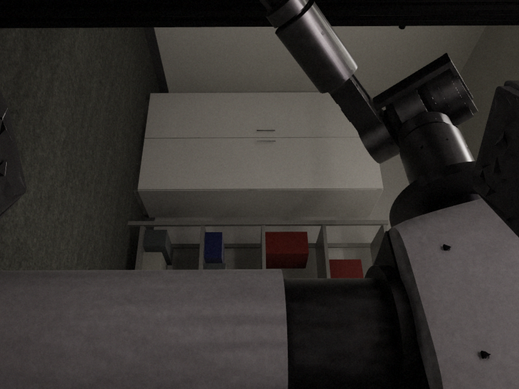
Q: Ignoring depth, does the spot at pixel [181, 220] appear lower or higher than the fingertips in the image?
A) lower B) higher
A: A
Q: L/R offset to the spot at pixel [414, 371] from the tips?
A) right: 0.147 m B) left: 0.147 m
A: A
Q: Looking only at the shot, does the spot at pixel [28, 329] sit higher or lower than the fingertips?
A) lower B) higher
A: A
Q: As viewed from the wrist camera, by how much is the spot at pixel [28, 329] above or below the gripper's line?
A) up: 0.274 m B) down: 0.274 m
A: B
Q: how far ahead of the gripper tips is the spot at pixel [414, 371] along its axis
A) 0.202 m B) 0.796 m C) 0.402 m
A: A
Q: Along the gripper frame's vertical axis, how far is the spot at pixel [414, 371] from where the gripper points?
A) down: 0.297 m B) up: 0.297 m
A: A
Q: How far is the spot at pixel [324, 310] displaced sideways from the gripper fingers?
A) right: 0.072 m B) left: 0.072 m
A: A
